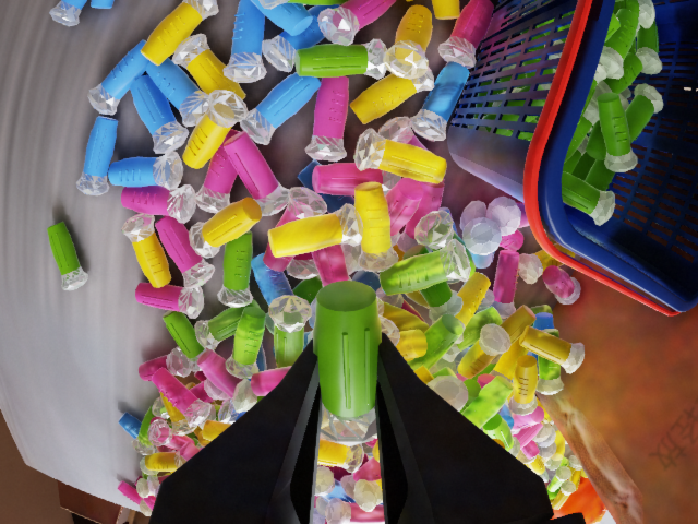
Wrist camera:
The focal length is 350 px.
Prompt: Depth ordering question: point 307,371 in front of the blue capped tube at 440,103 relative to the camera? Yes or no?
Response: Yes

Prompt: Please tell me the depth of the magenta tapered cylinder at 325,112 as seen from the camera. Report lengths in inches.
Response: 7.9 in.

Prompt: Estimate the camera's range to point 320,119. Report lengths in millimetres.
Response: Point 320,119 sits about 203 mm away.

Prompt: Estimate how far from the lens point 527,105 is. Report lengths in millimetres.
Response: It's 128 mm away.

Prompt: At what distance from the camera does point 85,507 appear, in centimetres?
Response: Close to 77.8 cm.

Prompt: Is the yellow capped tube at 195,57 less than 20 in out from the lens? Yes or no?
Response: Yes

